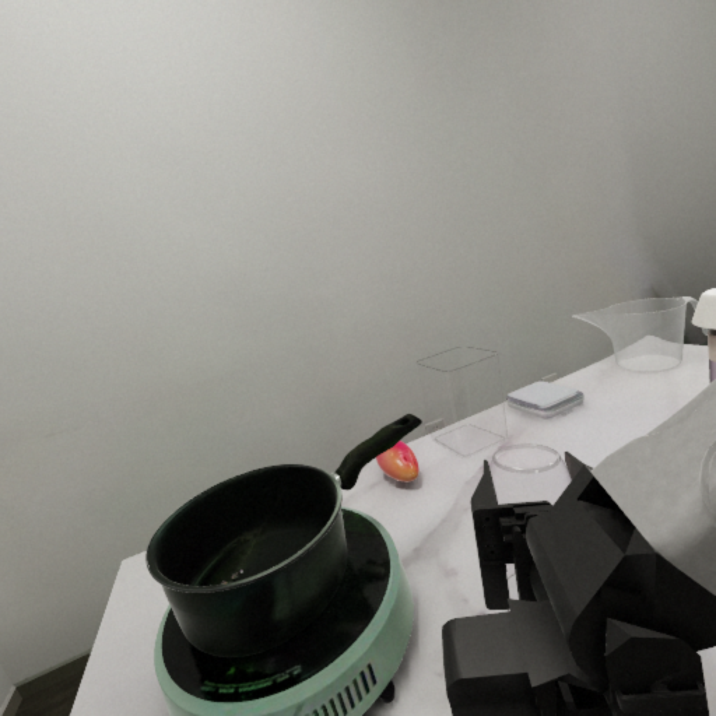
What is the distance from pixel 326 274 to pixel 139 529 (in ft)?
3.618

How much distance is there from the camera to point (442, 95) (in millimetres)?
1491

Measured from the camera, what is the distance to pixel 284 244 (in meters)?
1.359

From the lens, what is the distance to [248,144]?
1.273m

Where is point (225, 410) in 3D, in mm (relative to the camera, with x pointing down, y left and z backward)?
(186, 469, -1367)

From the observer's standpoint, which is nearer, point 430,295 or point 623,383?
point 623,383

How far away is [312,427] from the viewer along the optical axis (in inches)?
58.71

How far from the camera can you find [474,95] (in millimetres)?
1539

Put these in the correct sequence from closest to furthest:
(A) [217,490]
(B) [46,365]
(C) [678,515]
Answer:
(C) [678,515]
(A) [217,490]
(B) [46,365]

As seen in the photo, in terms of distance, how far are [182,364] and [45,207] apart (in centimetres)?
58.1

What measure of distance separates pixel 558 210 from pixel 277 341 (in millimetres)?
1412

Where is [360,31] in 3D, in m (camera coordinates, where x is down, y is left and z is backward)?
(-1.144, -0.007, -1.349)

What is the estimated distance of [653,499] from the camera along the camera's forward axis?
0.544 ft

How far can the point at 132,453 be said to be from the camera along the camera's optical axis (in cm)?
127.9

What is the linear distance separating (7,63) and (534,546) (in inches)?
63.17

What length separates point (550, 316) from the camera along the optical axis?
1839 mm

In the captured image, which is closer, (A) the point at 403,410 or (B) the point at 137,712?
(B) the point at 137,712

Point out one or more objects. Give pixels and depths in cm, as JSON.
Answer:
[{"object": "black saucepan", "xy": [288, 539], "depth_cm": 48.6}, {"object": "clear square container", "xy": [462, 395], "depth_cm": 66.7}, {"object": "translucent plastic pitcher", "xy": [648, 337], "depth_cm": 84.2}]
